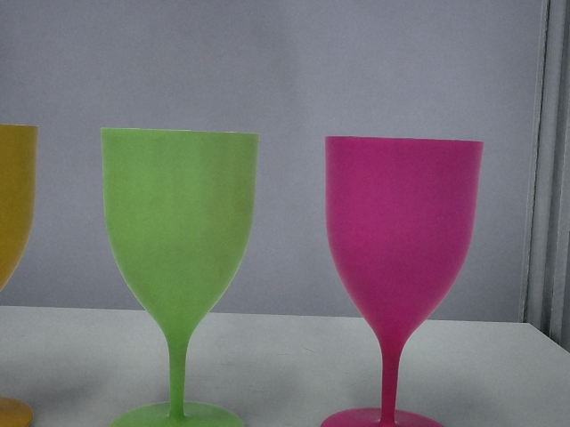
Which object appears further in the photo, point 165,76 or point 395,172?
point 165,76

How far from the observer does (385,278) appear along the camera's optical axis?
1.086ft

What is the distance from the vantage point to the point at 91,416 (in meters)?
0.388

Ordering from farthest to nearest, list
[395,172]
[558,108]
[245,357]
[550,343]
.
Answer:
[558,108] → [550,343] → [245,357] → [395,172]

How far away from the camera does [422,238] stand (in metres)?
0.322

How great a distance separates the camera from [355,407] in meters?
0.407

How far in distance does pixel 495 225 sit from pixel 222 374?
35.4cm

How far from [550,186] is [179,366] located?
434mm

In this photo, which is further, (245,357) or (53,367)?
(245,357)

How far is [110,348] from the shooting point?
1.685 feet

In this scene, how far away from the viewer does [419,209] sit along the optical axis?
1.047 ft

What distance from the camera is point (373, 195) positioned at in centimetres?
32.3

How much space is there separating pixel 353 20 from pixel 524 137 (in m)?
0.210

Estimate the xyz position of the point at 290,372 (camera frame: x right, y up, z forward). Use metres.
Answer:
(0.004, -0.113, 0.475)

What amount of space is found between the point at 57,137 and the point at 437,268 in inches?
18.58

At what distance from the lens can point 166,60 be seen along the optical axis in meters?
0.665

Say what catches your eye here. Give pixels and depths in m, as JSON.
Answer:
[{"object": "green wine glass", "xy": [158, 216], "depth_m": 0.319}, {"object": "pink wine glass", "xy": [405, 210], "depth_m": 0.319}]

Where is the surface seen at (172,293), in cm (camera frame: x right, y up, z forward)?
(-5.7, -4.0, 33.5)
